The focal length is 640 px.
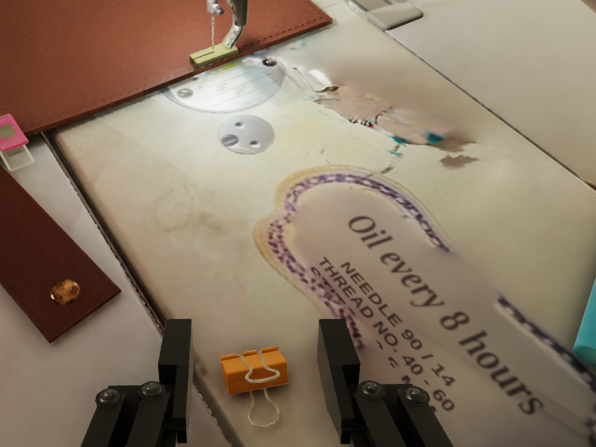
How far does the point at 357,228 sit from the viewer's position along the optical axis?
0.249 metres

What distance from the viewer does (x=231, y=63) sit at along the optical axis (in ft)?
1.004

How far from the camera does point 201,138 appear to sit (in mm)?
272

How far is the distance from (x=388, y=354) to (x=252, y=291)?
50mm

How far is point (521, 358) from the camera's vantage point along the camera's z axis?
22.2 cm

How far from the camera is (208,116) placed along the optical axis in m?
0.281

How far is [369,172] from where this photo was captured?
26.8 centimetres

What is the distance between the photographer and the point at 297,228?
0.807 ft

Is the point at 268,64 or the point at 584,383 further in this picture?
the point at 268,64

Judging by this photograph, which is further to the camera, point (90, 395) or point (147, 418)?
point (90, 395)

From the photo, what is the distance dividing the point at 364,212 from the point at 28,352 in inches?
5.27

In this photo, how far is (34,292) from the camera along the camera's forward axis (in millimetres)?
215

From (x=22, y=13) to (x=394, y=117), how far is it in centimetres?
19.5

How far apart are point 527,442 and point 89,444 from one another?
0.132 meters

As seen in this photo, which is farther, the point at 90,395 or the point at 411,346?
the point at 411,346

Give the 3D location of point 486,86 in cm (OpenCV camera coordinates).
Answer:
(8.9, -6.6, 31.4)

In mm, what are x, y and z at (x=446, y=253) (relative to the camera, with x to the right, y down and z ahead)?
(54, 11, 246)

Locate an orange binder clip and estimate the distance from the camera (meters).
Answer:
[240, 373], 0.196 meters
